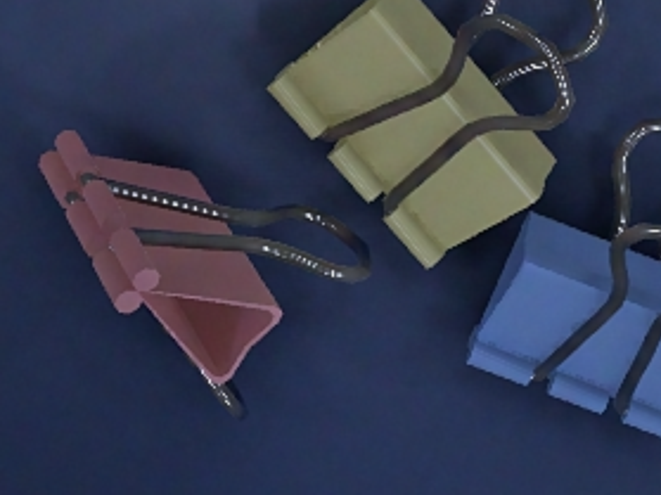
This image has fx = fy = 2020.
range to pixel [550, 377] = 12.5 centimetres
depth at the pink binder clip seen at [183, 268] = 11.2 centimetres
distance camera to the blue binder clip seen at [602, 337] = 12.0 centimetres
